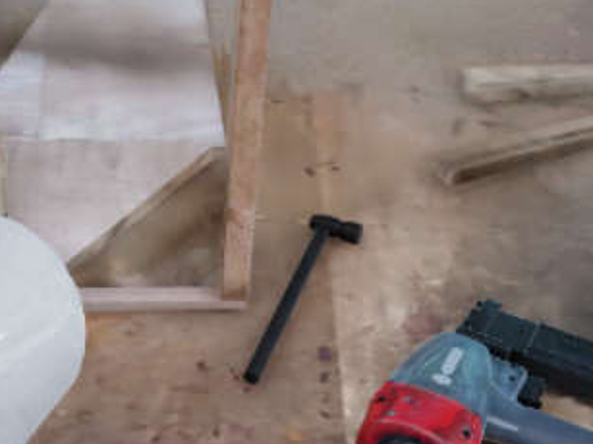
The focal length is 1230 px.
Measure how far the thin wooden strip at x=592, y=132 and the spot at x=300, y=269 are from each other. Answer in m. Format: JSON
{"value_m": 0.47}

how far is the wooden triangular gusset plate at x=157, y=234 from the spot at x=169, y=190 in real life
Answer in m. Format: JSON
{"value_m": 0.04}

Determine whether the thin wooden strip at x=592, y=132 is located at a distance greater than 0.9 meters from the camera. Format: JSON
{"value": true}

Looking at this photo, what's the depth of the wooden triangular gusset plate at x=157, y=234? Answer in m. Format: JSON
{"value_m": 1.12}

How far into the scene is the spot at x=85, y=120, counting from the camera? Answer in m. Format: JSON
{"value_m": 1.39}

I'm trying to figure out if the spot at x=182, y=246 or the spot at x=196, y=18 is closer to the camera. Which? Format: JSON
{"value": "spot at x=182, y=246"}

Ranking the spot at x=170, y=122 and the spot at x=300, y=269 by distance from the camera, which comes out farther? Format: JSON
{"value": "spot at x=170, y=122"}

